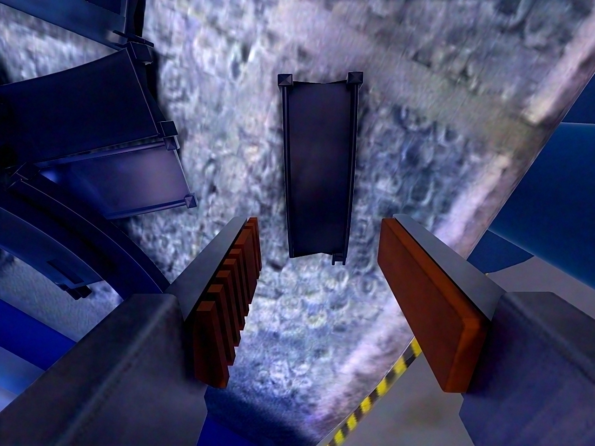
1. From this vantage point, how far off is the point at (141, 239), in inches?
Looking through the camera, the point at (141, 239) is about 3.4 in away.
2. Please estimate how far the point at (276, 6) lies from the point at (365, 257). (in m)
The Euclidean distance from the point at (276, 6) to the point at (365, 257) measures 0.076 m.
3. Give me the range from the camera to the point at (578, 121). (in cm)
Looking through the camera, the point at (578, 121) is about 46.2 cm away.
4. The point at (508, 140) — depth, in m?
The point at (508, 140) sits 0.070 m from the camera.
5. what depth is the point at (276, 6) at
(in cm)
Looking through the camera, the point at (276, 6) is about 6.1 cm away.
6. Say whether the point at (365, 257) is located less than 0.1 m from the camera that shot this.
yep
